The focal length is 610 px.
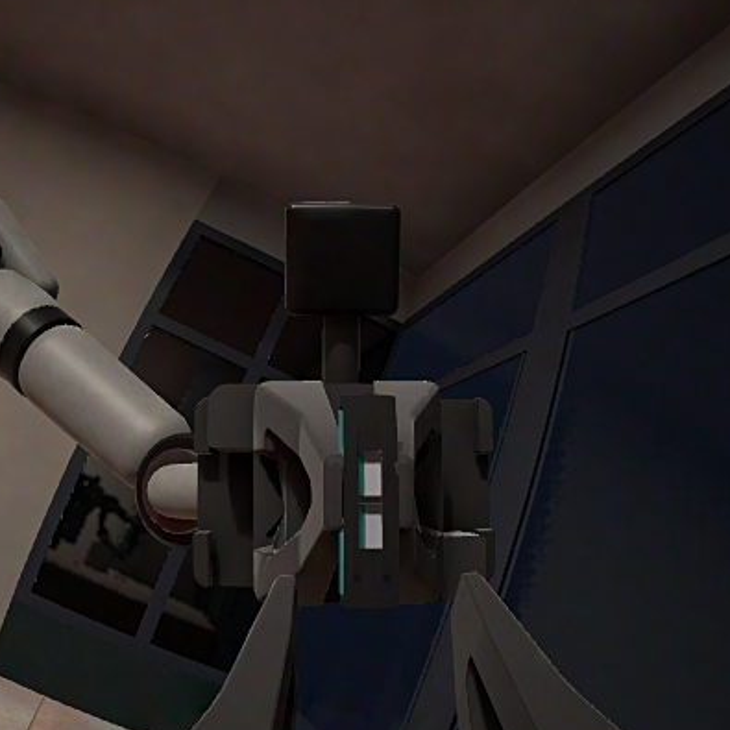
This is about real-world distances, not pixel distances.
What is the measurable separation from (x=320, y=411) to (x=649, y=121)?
1.696 metres

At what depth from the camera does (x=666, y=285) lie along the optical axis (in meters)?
1.131

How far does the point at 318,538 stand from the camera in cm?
11.5

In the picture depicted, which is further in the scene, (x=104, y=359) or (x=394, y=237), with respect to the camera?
(x=104, y=359)

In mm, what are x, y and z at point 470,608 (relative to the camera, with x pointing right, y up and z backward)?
(18, -40, -94)

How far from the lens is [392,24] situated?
1680 mm

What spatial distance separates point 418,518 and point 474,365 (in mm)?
1688

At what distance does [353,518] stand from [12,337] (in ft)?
1.109

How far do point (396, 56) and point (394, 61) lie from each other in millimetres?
25

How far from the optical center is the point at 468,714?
0.294 feet

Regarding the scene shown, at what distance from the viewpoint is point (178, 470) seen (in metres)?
0.293

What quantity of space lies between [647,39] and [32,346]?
1.706 meters

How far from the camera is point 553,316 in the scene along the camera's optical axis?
1509 millimetres

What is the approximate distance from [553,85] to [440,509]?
184.3 centimetres

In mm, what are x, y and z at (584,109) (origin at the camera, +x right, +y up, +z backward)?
(690, 806, -1717)

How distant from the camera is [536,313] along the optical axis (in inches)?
63.15

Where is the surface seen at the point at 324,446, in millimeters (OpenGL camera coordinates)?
(-8, -16, -118)

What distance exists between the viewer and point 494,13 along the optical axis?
5.014 feet

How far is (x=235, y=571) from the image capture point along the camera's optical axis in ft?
0.641
